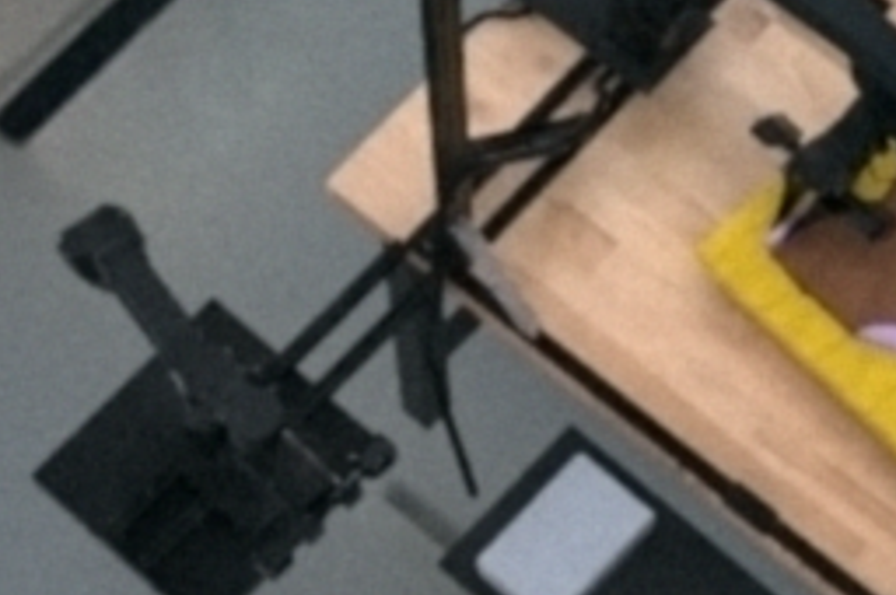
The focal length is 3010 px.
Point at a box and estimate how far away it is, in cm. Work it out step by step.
Location: (568, 516)
Endpoints: (528, 506), (601, 579)
Apparent span = √((601 - 528)² + (579 - 506)²) = 103 px
Actual span ≈ 11.4 cm
Distance = focal length × actual span / apparent span = 3010 × 11.4 / 103 = 333.1 cm
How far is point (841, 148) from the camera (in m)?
3.21
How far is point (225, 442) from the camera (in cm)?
318.3
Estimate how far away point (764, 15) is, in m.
3.51
